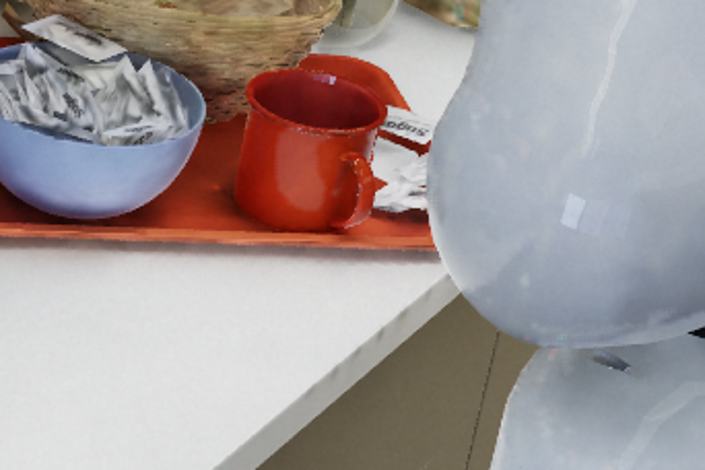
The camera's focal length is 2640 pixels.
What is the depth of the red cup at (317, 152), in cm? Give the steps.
Physical size ~ 8.2 cm
Edge pixels: (241, 144), (370, 158)
Size in pixels = sqrt((370 - 241)**2 + (158 - 144)**2) = 130 px
Distance from the camera = focal length * physical size / size in pixels = 2640 * 8.2 / 130 = 166.5 cm
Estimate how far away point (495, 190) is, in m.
0.843
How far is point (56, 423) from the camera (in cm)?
144.2
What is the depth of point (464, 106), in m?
0.865
